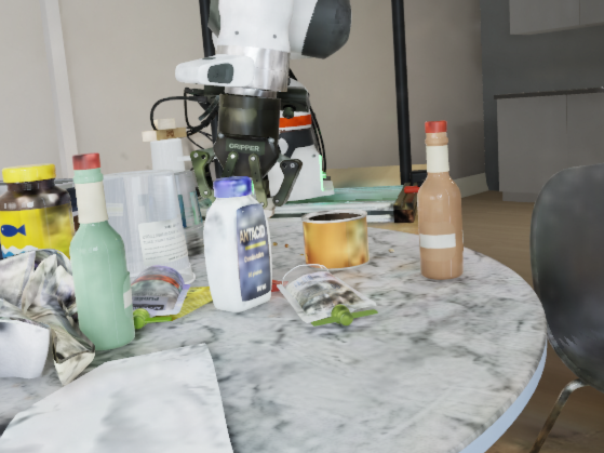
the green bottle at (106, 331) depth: 61.3 centimetres
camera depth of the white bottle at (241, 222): 68.6 centimetres
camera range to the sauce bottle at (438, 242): 75.3 centimetres
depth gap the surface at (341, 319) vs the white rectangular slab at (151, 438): 21.1 centimetres
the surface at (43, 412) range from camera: 46.9 centimetres
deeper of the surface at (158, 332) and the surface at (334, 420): The surface at (158, 332)
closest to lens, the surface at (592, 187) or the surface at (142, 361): The surface at (142, 361)
